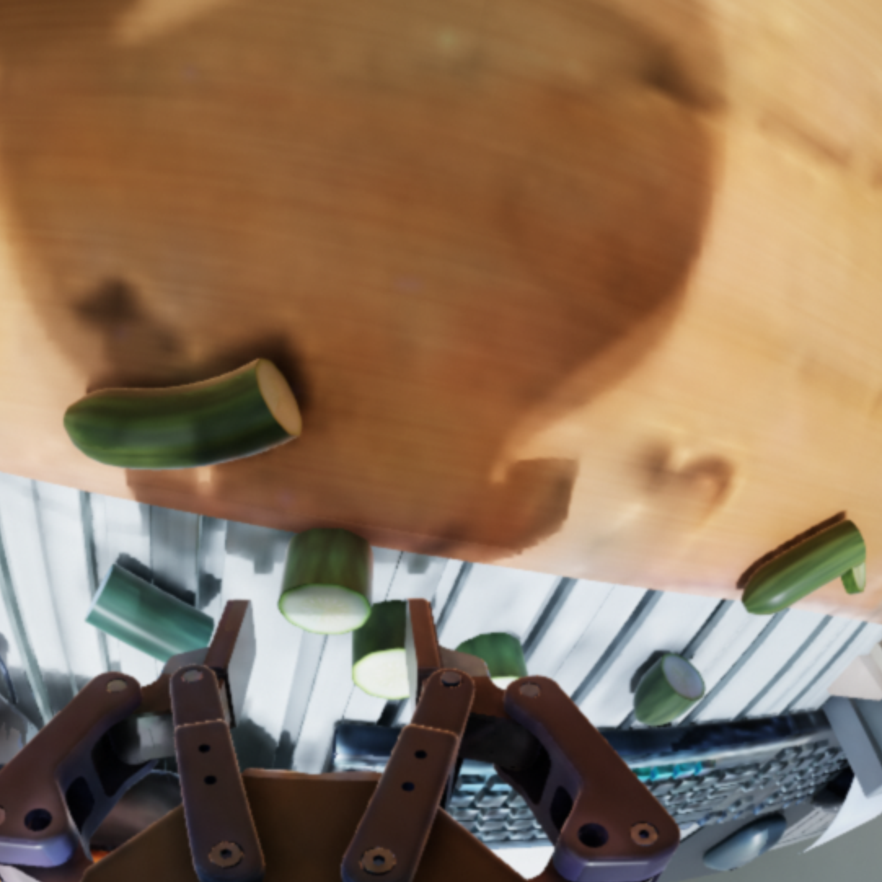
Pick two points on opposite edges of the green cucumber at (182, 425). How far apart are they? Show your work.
Physical span ≈ 2.2 cm
Opposite edges: (175, 386), (191, 467)
Span in pixels = √((191 - 175)² + (467 - 386)²) = 83 px
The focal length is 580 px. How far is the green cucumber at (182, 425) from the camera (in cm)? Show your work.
Depth = focal length · physical span / span in pixels = 580 · 2.2 / 83 = 15.4 cm
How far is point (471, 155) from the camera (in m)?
0.13
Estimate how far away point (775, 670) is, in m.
0.26
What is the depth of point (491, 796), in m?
0.27
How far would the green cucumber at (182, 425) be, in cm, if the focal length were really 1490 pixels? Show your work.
Depth = focal length · physical span / span in pixels = 1490 · 2.2 / 83 = 39.5 cm
